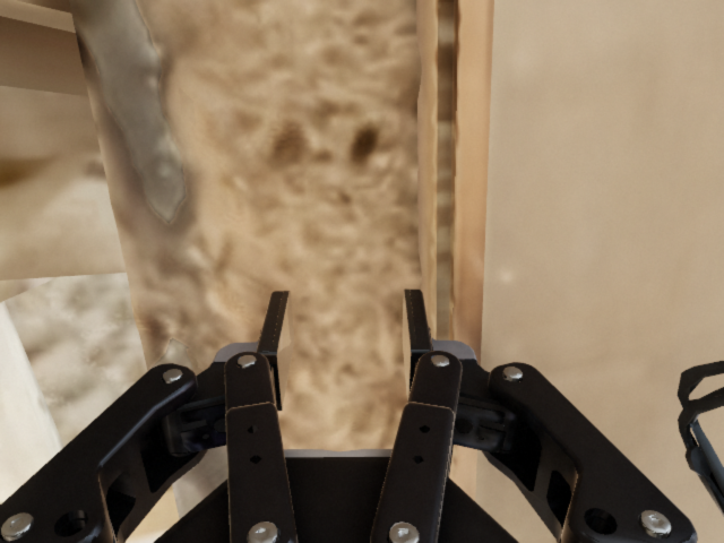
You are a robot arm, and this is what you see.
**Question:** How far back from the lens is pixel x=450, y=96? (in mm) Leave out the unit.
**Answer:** 179

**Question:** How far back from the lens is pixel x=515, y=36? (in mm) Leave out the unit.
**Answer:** 143

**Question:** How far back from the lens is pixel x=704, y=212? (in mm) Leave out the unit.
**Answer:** 179

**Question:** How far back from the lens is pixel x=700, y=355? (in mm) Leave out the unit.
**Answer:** 200

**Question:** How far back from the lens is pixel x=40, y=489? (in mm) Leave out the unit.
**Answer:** 117

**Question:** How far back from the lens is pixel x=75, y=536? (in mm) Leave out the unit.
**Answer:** 107

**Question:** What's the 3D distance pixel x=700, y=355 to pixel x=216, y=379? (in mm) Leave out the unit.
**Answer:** 164

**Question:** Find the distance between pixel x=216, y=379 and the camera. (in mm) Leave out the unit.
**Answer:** 156

